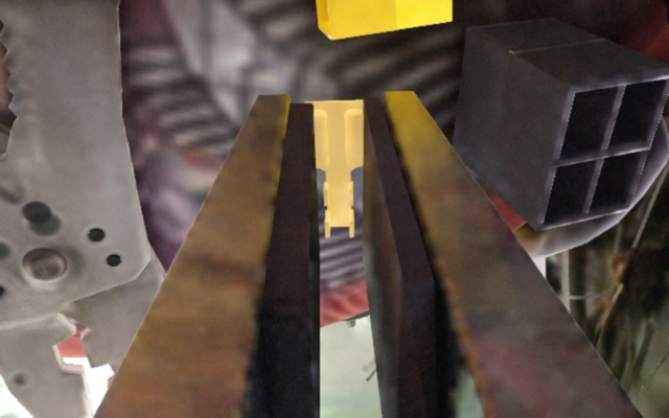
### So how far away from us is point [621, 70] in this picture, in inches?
Around 3.5 inches.

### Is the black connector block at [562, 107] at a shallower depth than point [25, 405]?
Yes.

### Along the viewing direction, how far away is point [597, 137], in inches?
Around 3.7 inches.

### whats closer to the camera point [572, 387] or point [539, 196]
Point [572, 387].

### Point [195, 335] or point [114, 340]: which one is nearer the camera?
Point [195, 335].

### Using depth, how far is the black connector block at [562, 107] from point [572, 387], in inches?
Around 2.7 inches.

